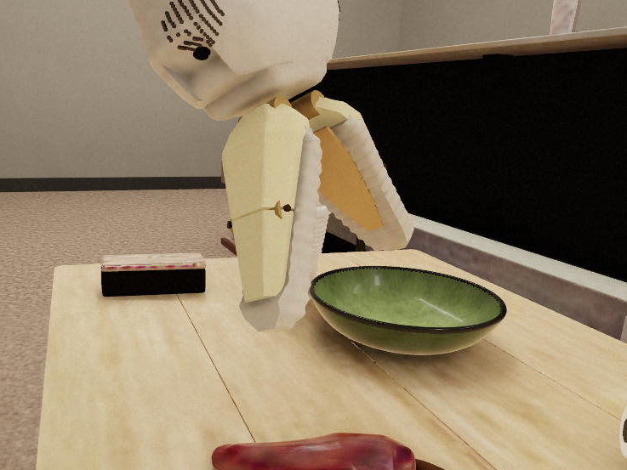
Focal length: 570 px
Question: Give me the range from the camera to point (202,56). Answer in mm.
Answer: About 248 millimeters.

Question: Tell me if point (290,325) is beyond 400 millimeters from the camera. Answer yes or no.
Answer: no

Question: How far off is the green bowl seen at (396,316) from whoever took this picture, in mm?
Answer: Around 670 millimeters.

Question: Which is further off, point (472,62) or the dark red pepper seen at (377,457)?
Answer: I'd go with point (472,62).

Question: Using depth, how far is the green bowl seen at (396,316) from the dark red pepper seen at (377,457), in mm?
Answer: I'd say 325 millimeters.

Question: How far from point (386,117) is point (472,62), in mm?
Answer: Somewhere around 367 millimeters.

